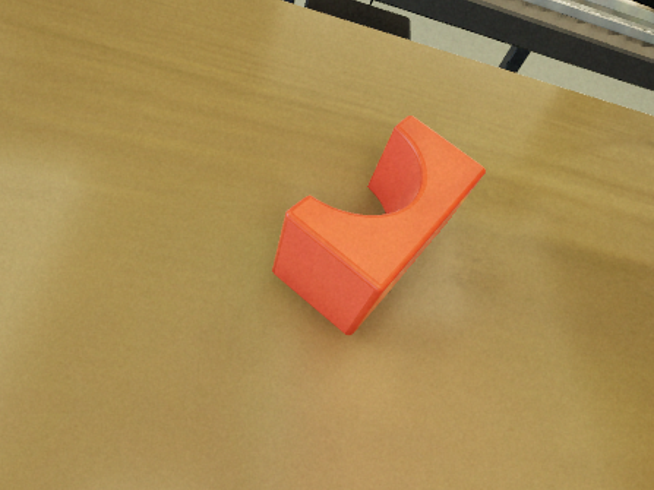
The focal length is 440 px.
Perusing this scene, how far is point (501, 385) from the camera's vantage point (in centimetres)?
12.4

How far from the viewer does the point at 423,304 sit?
0.13 meters

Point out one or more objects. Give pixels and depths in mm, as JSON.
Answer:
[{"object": "red arch block", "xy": [354, 258], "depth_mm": 101}]

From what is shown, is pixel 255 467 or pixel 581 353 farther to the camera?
pixel 581 353

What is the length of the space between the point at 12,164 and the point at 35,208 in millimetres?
17

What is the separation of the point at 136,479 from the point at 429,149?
0.11 metres

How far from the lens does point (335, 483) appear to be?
102mm

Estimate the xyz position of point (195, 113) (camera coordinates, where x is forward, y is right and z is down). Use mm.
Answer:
(155, -45, -46)

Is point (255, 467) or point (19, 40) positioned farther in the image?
point (19, 40)

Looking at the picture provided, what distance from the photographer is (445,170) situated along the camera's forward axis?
12.3 cm

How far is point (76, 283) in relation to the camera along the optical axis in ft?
0.38

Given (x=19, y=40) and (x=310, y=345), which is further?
(x=19, y=40)

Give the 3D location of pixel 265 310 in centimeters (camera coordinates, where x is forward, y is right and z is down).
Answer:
(12.1, -1.7, 1.8)

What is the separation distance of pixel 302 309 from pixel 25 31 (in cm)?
13.7

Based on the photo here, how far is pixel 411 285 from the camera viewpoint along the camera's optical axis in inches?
5.35

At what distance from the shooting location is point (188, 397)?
106 mm

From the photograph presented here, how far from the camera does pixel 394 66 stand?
0.20 metres
